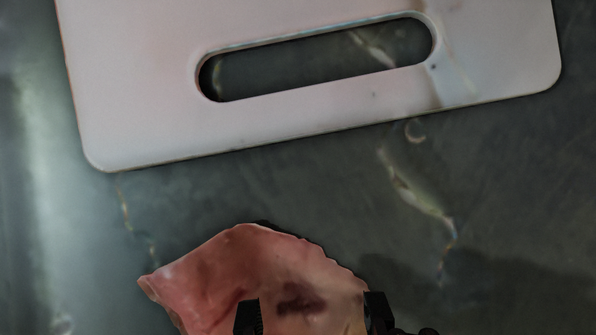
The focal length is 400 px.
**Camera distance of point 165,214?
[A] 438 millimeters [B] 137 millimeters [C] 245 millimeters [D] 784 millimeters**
[C]

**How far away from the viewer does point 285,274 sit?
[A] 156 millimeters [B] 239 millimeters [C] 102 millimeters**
[B]

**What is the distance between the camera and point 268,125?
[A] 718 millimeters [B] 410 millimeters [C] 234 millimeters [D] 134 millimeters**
[C]

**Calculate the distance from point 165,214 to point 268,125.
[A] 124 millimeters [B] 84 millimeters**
[B]

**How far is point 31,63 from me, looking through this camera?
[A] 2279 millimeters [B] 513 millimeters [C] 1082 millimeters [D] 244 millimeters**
[D]

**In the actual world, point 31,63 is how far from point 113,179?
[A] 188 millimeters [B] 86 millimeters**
[B]

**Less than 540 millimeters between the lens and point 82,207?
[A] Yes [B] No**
[A]

